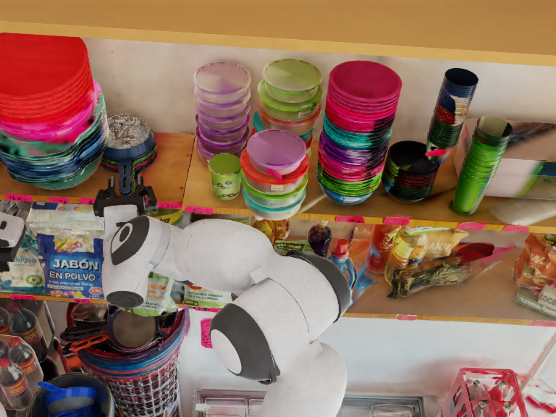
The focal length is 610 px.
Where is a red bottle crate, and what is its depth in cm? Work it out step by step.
Pixel: (465, 400)
Opposite edges: (448, 392), (521, 392)
Size in the image = 521 - 448 = 73 px
Real size: about 27.6 cm
Distance from the camera = focal length * real size / size in the image = 610 * 27.6 / 73 = 230.6 cm
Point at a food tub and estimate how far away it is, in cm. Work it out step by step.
Pixel: (284, 82)
Opposite edges: (263, 80), (321, 80)
Size in the image = 321 - 263 = 58 px
Real size: about 12.8 cm
Distance from the camera = focal length * real size / size in the image = 610 * 12.8 / 58 = 134.6 cm
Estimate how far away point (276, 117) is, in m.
1.383
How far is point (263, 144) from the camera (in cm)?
134.1
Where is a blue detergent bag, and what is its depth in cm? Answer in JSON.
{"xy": [74, 251], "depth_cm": 157.1}
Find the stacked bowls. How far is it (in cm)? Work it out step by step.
Pixel: (355, 124)
Opposite edges: (338, 203), (369, 61)
Size in the image = sqrt((369 - 338)^2 + (203 - 61)^2) = 145 px
Real size: about 32.4 cm
Distance from the camera = focal length * real size / size in the image = 610 * 32.4 / 145 = 136.3 cm
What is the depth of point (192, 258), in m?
0.902
